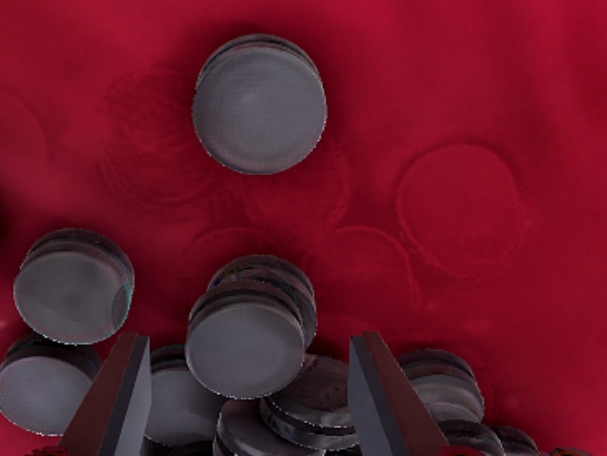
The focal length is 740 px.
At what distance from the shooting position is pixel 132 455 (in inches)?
6.21

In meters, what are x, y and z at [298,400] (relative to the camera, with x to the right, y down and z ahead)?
(-0.002, 0.049, 0.210)

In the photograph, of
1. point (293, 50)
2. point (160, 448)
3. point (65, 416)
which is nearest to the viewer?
point (293, 50)

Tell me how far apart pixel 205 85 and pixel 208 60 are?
1.0 centimetres

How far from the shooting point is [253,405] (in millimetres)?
227

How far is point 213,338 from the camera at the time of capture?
0.201 meters

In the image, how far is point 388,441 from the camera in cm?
14.4

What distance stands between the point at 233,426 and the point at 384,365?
0.060m

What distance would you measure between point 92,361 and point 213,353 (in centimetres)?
4.9

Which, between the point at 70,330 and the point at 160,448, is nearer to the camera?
the point at 70,330

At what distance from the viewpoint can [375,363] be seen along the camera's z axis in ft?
0.577

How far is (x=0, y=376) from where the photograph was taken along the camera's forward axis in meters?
0.219

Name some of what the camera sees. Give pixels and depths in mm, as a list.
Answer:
- grey disc [243,356]: 204 mm

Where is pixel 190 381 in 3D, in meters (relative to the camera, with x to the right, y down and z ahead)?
(-0.035, 0.047, 0.224)

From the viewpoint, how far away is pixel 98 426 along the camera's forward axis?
0.142m

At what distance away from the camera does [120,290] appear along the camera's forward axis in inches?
8.12

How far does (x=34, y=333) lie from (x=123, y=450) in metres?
0.094

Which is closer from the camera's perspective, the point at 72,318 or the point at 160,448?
the point at 72,318
